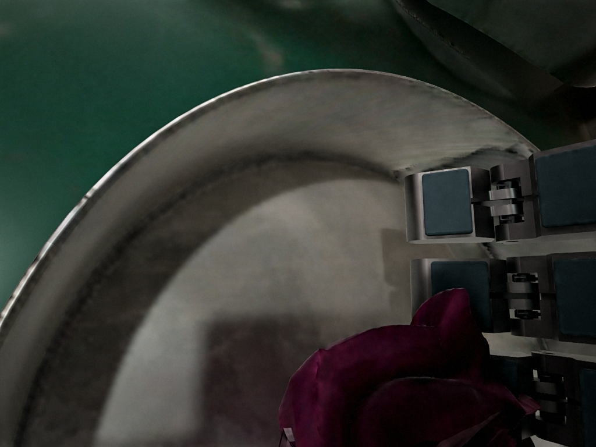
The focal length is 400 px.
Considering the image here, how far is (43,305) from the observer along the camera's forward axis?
0.088 meters

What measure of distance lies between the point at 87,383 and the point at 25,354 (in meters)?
0.034

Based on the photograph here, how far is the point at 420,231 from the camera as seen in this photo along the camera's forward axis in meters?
0.140

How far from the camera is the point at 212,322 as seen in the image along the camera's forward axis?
0.139 m

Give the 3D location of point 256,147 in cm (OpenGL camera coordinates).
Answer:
(-1.6, 3.0, -15.5)

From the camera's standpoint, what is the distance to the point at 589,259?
11.4 centimetres

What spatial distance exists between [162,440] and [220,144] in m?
0.095

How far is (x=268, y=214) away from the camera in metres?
0.163

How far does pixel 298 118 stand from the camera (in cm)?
14.6

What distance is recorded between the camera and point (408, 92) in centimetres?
14.7

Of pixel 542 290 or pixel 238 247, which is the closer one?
pixel 542 290

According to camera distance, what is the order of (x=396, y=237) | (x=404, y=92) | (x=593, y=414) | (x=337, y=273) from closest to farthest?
(x=593, y=414), (x=404, y=92), (x=337, y=273), (x=396, y=237)

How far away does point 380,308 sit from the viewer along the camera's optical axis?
0.563 ft

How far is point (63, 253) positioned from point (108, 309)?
0.051m

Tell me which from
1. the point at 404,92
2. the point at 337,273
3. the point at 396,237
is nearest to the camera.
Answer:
the point at 404,92

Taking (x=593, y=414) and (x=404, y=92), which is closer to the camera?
(x=593, y=414)

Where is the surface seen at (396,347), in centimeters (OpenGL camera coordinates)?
(2.7, -3.4, -11.0)

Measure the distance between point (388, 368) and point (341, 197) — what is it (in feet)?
0.301

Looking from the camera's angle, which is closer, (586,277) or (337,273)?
(586,277)

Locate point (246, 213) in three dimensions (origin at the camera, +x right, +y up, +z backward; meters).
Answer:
(-0.021, 0.004, -0.159)

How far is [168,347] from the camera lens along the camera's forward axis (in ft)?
0.429

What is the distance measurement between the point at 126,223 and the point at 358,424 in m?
0.087
